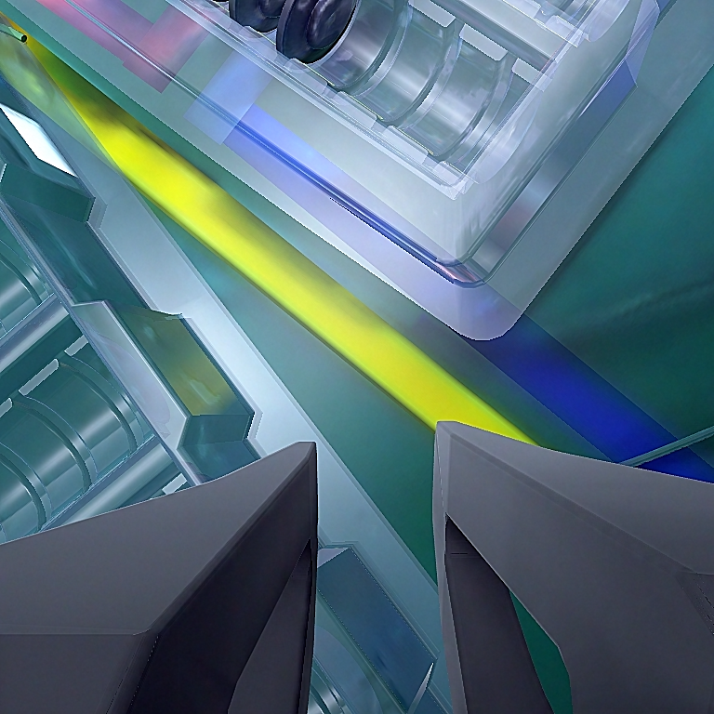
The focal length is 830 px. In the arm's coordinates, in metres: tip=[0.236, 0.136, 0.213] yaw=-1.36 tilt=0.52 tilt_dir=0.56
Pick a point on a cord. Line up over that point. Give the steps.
Cord: at (635, 460)
Where the gripper would land: (459, 458)
Error right in the picture ≈ 0.053 m
Error up in the picture ≈ -0.001 m
Picture right, in the arm's axes = (cos(yaw), sin(yaw)) = (cos(-1.36), sin(-1.36)) = (0.209, -0.978)
Picture up, in the arm's axes = (-sin(yaw), cos(yaw)) = (0.978, 0.209)
Move = error right · picture right + error up · picture up = 0.053 · (0.209, -0.978) + (-0.001) · (0.978, 0.209) = (0.010, -0.052) m
Target = tip + move = (0.236, 0.136) + (0.010, -0.052) = (0.246, 0.084) m
Length of the move = √(0.010² + (-0.052)²) = 0.053 m
Lined up already (within 0.02 m)? 0.053 ≥ 0.02, so no
